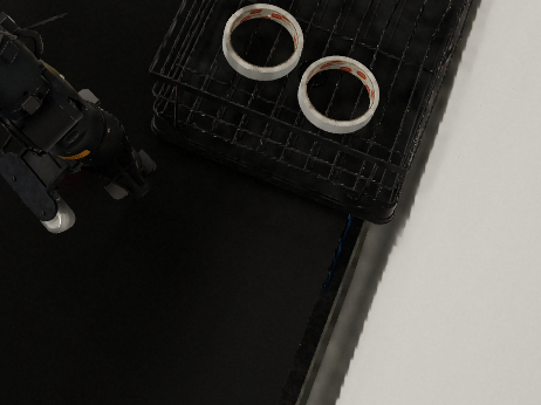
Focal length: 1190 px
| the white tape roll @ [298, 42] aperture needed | 0.3 ft |
